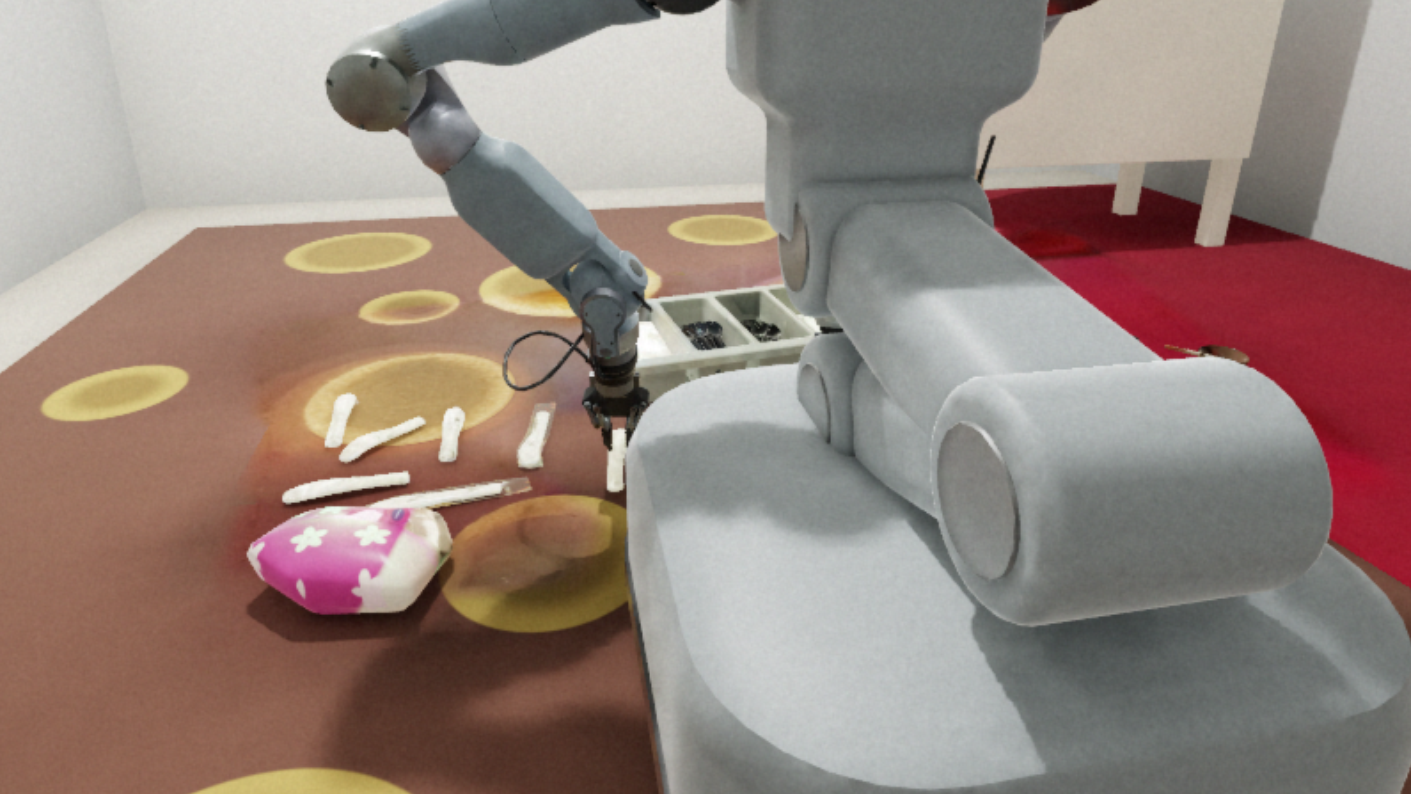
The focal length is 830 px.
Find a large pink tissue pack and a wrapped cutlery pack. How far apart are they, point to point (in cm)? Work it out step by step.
Large pink tissue pack: pixel (386, 562), depth ≈ 95.0 cm
Wrapped cutlery pack: pixel (407, 500), depth ≈ 115.0 cm
Offset across the image ≈ 4.9 cm
Depth offset = 115.0 − 95.0 = 20.0 cm
Distance = √(offset across the image² + depth offset²) = √(4.9² + 20.0²) = 20.6 cm
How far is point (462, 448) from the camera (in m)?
1.32
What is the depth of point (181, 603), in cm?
98.3
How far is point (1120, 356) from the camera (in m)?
0.57
